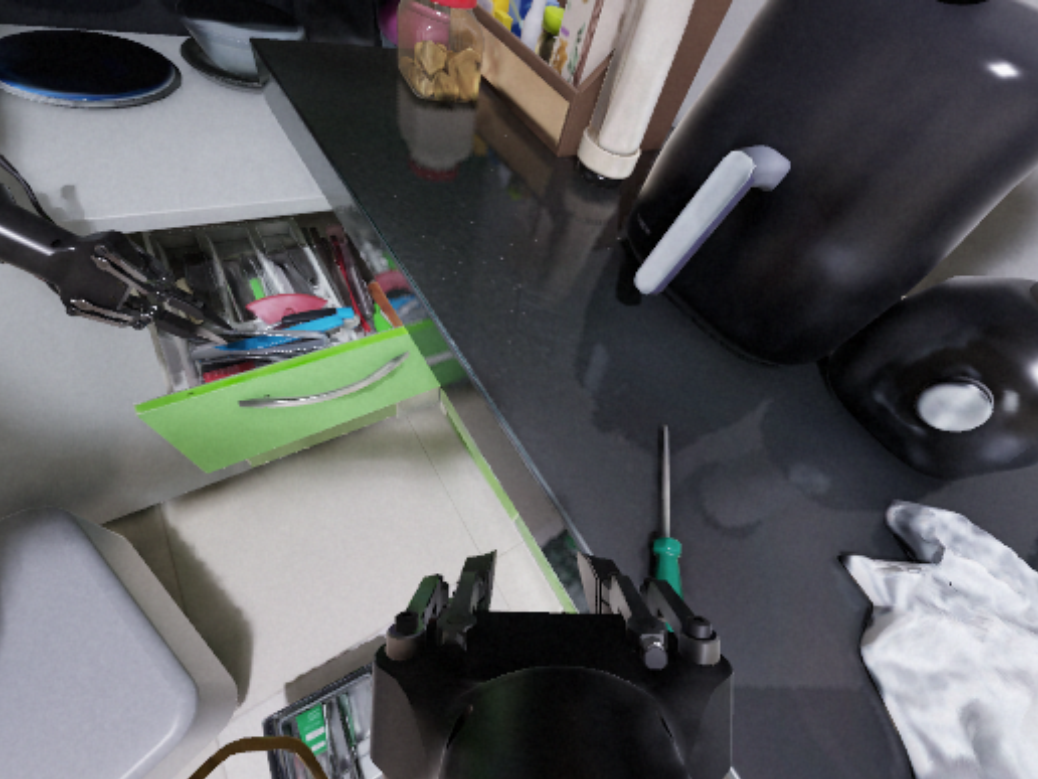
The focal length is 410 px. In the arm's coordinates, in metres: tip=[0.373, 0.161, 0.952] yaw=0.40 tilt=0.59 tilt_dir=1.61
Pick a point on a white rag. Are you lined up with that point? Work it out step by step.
White rag: pixel (950, 659)
Where the gripper would land: (435, 644)
Offset right in the picture ~ 0.298 m
Offset up in the picture ~ -0.045 m
Picture right, in the arm's axes = (cos(yaw), sin(yaw)) = (cos(0.40), sin(0.40)) = (0.921, 0.389)
Picture up, in the arm's axes = (-sin(yaw), cos(yaw)) = (-0.389, 0.921)
Move = offset right * picture right + offset up * picture up = 0.298 * (0.921, 0.389) + (-0.045) * (-0.389, 0.921) = (0.292, 0.074) m
New position = tip + move = (0.373, 0.161) + (0.292, 0.074) = (0.665, 0.235) m
Distance to move = sqrt(0.292**2 + 0.074**2) = 0.301 m
Lined up (within 0.02 m)? 0.301 >= 0.02, so no
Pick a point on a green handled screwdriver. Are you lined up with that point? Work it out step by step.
Green handled screwdriver: pixel (664, 548)
Where the gripper would land: (435, 644)
Offset right in the picture ~ 0.094 m
Offset up in the picture ~ 0.016 m
Picture right, in the arm's axes = (cos(yaw), sin(yaw)) = (cos(0.40), sin(0.40)) = (0.921, 0.389)
Picture up, in the arm's axes = (-sin(yaw), cos(yaw)) = (-0.389, 0.921)
Move = offset right * picture right + offset up * picture up = 0.094 * (0.921, 0.389) + 0.016 * (-0.389, 0.921) = (0.080, 0.051) m
New position = tip + move = (0.373, 0.161) + (0.080, 0.051) = (0.453, 0.212) m
Distance to move = sqrt(0.080**2 + 0.051**2) = 0.095 m
Lined up (within 0.02 m)? 0.095 >= 0.02, so no
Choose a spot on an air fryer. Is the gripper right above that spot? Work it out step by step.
Air fryer: pixel (847, 174)
Where the gripper would land: (435, 644)
Offset right in the picture ~ 0.200 m
Offset up in the picture ~ 0.250 m
Picture right, in the arm's axes = (cos(yaw), sin(yaw)) = (cos(0.40), sin(0.40)) = (0.921, 0.389)
Picture up, in the arm's axes = (-sin(yaw), cos(yaw)) = (-0.389, 0.921)
Move = offset right * picture right + offset up * picture up = 0.200 * (0.921, 0.389) + 0.250 * (-0.389, 0.921) = (0.087, 0.308) m
New position = tip + move = (0.373, 0.161) + (0.087, 0.308) = (0.460, 0.469) m
Distance to move = sqrt(0.087**2 + 0.308**2) = 0.320 m
Lined up (within 0.02 m)? 0.320 >= 0.02, so no
